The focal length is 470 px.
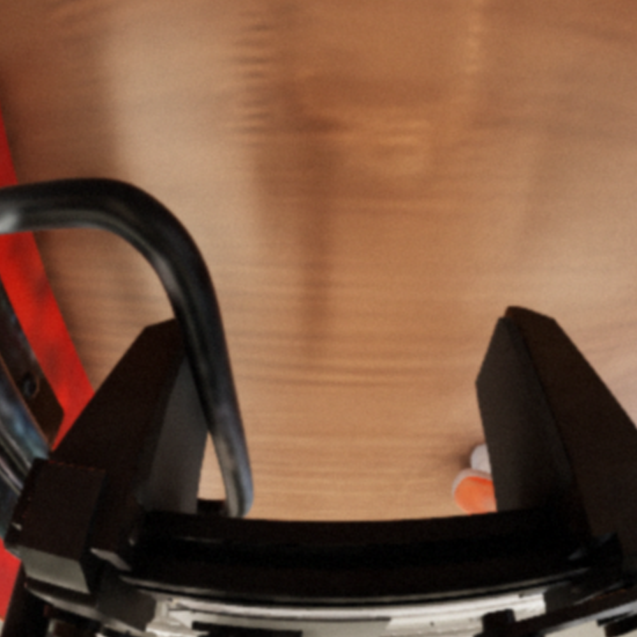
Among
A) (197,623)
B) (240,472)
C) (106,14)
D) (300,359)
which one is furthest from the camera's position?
(197,623)

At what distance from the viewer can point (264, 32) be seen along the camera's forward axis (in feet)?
0.250

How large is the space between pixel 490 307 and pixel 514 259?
0.016 meters

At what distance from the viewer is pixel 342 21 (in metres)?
0.075

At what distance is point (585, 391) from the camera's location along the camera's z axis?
0.063 m

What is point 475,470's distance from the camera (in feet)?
0.525

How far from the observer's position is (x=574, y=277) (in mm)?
114

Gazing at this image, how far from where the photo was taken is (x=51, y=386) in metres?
0.123

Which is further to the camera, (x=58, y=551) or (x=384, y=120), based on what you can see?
(x=384, y=120)

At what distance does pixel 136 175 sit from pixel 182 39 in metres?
0.033

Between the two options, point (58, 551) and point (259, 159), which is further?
point (259, 159)

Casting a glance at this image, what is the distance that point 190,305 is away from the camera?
65mm

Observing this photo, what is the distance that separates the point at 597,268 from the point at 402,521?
94 millimetres

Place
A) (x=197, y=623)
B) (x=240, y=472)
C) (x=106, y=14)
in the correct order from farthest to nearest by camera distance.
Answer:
(x=197, y=623) > (x=240, y=472) > (x=106, y=14)

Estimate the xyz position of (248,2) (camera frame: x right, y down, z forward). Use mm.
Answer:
(-14, -58, 72)

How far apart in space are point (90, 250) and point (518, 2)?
0.380 feet

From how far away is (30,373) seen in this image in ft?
0.356

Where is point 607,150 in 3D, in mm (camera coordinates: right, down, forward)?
(67, -37, 89)

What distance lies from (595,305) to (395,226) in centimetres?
6.8

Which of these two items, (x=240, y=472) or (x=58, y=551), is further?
(x=240, y=472)

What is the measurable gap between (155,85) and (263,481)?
158mm

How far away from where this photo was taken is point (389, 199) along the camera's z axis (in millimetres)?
101

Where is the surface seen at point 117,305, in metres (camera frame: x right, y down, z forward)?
(-0.057, -0.003, 0.125)
